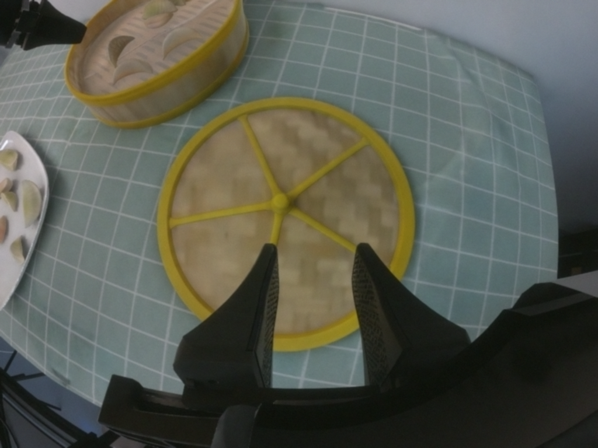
Tell me how far into the scene the green dumpling near [35, 198] sits, measured from the camera. Answer in a sentence. Measured from the camera, the green dumpling near [35, 198] is 26.0cm away.
Report the depth value at the bamboo steamer basket near [162, 97]. Answer in a sentence. The bamboo steamer basket near [162, 97] lies at roughly 26.0cm from the camera.
Tell me how far it is between the bamboo steamer basket near [162, 97] and the beige dumpling near [127, 69]. Answer in a sentence. The vector from the bamboo steamer basket near [162, 97] to the beige dumpling near [127, 69] has a length of 8.3cm.
Work out how far point [243, 296] is from point [174, 374]. Answer in a sentence. As the crow flies, point [243, 296] to point [174, 374] is 22.9cm.
Has point [174, 374] got more than 49cm of space between it and the camera? no
Kindly provide the distance between the green dumpling near [35, 198] and point [139, 3]. Answer in a sentence. The distance from the green dumpling near [35, 198] to point [139, 3] is 33.9cm.
Give an estimate of the distance between point [282, 185] and point [351, 223]. Answer in a sentence. A string stretched from point [282, 185] to point [351, 223] would measure 6.9cm.
